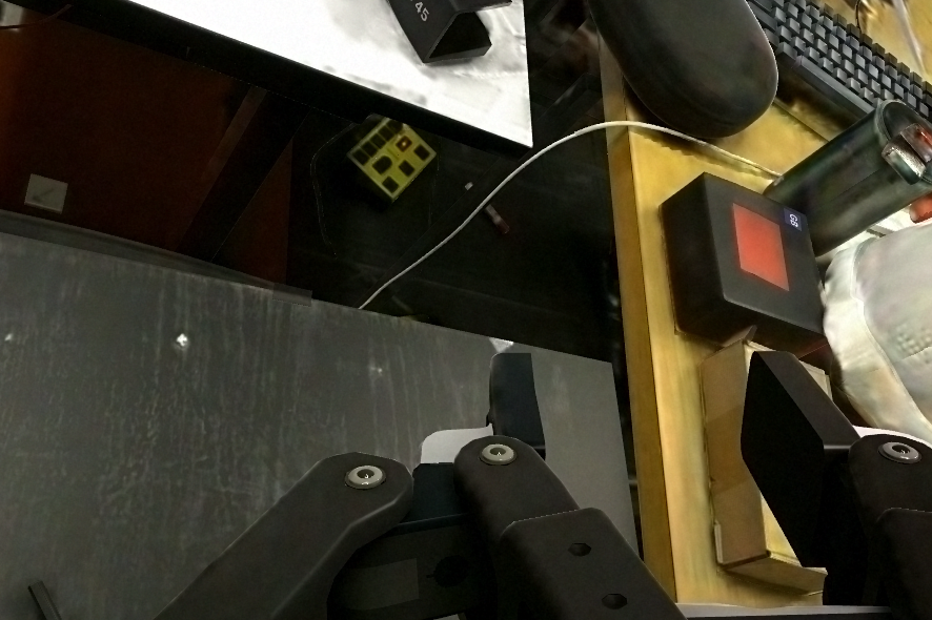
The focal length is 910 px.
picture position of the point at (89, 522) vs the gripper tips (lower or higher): lower
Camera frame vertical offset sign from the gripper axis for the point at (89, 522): down
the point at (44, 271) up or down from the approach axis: down
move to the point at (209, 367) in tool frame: left 0.174m, down 0.126m, forward 0.309m
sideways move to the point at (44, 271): left 0.256m
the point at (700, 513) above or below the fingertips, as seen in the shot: below
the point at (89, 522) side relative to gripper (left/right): left
